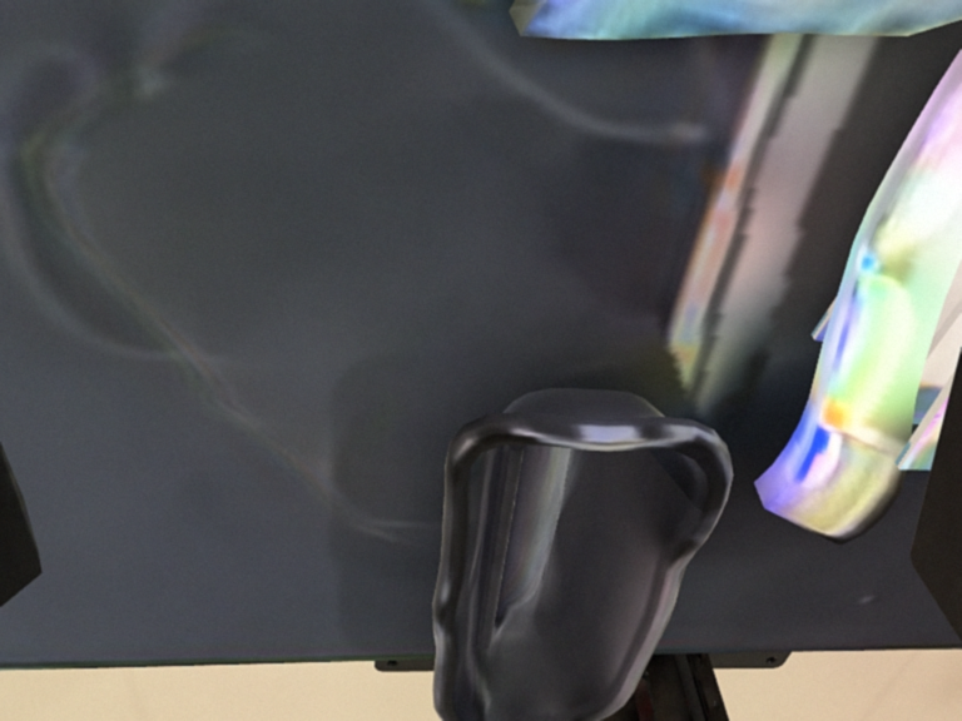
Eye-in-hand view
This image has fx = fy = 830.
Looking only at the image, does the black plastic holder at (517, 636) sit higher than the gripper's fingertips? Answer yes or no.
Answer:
no
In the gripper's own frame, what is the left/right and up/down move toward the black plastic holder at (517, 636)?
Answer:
0.6 cm to the right; 13.2 cm down
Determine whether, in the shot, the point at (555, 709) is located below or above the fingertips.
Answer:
below
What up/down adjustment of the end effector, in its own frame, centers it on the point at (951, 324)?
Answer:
2.7 cm down
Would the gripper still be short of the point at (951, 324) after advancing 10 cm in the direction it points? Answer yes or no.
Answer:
no
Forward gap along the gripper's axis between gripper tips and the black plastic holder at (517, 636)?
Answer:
11.3 cm
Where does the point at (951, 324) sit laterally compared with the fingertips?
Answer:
8.2 cm to the right
